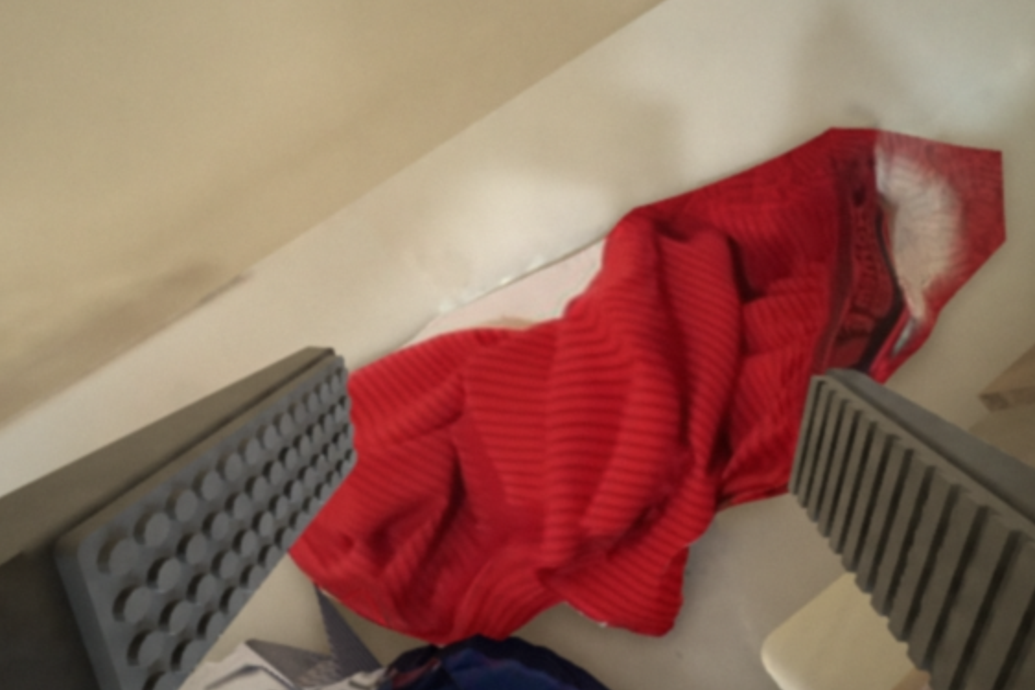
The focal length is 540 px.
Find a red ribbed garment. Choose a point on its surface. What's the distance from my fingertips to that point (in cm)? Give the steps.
Where the fingertips would meet: at (574, 400), depth ≈ 10.6 cm
Red ribbed garment: at (479, 453), depth ≈ 21.1 cm
Ahead = object depth − fingertip depth = 21.1 − 10.6 = 10.5 cm
Right of the fingertips ≈ -3.2 cm
Down from the fingertips ≈ 2.2 cm
Total distance = √(ahead² + right² + down²) = √(10.5² + (-3.2)² + 2.2²) = 11.2 cm
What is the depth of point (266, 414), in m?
0.070
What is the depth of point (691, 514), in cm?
19.4
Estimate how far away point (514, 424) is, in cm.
21.0
